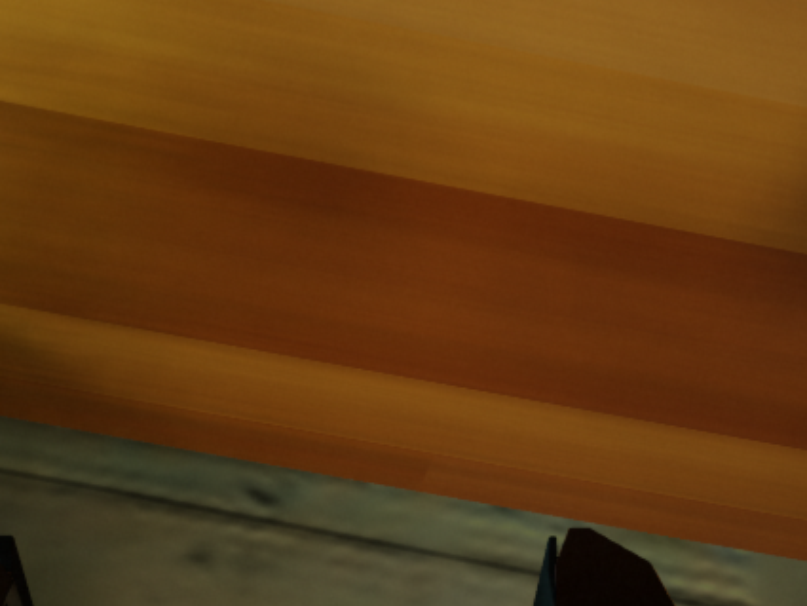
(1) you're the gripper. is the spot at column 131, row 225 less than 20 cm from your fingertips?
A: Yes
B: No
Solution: A
